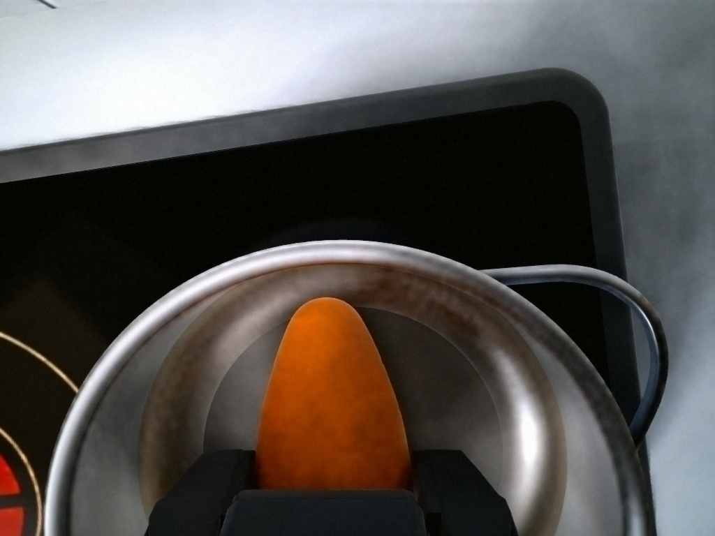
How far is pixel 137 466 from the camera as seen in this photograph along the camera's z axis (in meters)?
0.196

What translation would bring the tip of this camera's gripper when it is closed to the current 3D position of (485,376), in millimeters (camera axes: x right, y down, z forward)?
(39, -23, 21)

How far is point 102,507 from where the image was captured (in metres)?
0.174

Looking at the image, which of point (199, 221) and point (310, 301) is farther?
point (199, 221)

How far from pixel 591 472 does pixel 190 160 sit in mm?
125

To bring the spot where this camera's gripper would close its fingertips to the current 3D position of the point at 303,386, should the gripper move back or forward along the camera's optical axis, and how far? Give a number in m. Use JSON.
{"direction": "back", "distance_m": 0.020}

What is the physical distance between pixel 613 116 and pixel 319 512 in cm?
13.8

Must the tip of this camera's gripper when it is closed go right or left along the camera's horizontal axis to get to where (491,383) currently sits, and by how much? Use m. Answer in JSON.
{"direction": "right", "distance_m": 0.041}

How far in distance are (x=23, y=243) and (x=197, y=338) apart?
53mm

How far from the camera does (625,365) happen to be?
0.658ft

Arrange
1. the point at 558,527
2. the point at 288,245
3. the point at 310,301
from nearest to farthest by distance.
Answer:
the point at 288,245 < the point at 310,301 < the point at 558,527

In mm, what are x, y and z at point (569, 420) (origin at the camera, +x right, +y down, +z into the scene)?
(51, 37, 184)

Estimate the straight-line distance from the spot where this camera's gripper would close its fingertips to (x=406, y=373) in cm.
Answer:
3.7

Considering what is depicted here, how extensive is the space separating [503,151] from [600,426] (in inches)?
3.04

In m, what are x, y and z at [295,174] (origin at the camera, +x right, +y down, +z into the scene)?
(-0.016, -0.024, 0.198)

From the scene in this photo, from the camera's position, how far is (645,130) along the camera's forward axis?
19.8 centimetres

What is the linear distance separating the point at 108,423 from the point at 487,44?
0.429ft

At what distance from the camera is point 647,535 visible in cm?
15.0

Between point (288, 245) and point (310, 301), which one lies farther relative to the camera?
point (310, 301)

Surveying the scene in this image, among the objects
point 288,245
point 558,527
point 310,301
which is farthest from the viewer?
point 558,527

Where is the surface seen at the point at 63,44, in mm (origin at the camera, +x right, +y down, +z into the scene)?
(-77, -59, 200)

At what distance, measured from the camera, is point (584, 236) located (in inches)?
7.78

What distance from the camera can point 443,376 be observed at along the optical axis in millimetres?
201

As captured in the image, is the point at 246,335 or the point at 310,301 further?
the point at 246,335

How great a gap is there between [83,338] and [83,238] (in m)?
0.027

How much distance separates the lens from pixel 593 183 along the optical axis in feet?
0.644

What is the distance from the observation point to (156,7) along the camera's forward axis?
198mm
